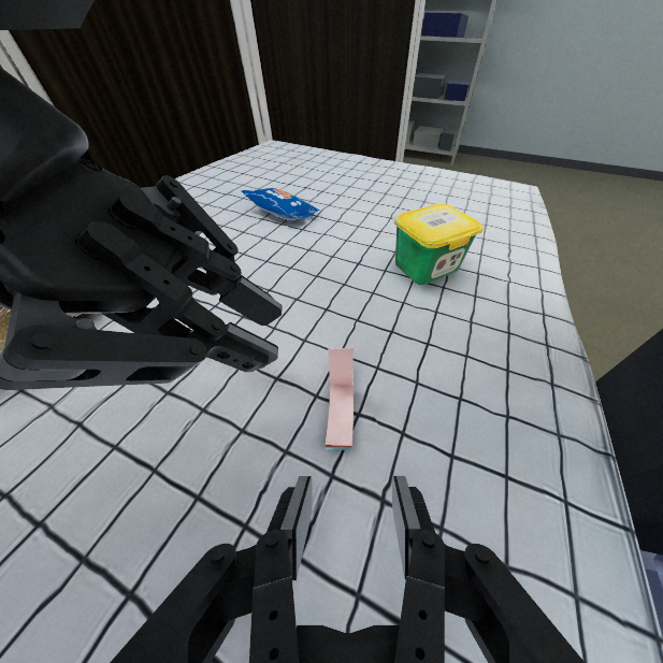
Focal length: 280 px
The camera sees the spot at pixel 111,174 at a depth of 14.1 centimeters.
The green box at 409,251 lies at roughly 30.7 centimeters from the camera.
The Euclidean distance from the blue snack bag at 264,199 to the pink strip at 336,416 measures 35.6 centimeters.
Given the pink strip at 336,416 and the spot at pixel 427,645, the farther one from the lens is the pink strip at 336,416.
The pink note at 339,369 sits 22.8 centimeters from the camera.
The depth of the blue snack bag at 264,199 minus the depth of the spot at pixel 311,635 comes out to 33.0 centimeters.
